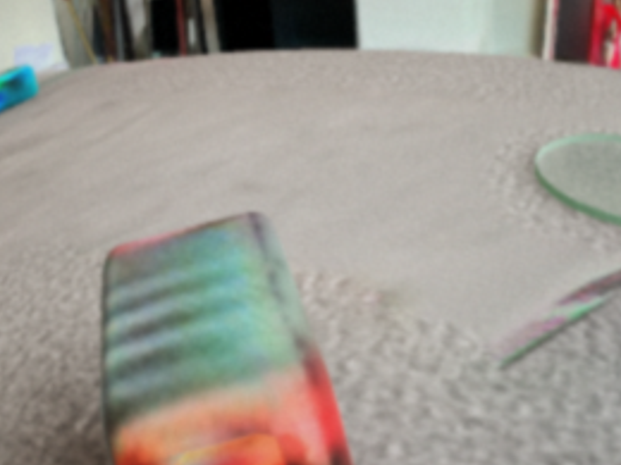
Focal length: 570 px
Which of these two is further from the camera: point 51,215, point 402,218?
point 51,215
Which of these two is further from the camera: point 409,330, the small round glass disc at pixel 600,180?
small round glass disc at pixel 600,180
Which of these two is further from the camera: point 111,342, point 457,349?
point 457,349
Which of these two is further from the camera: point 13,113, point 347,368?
point 13,113
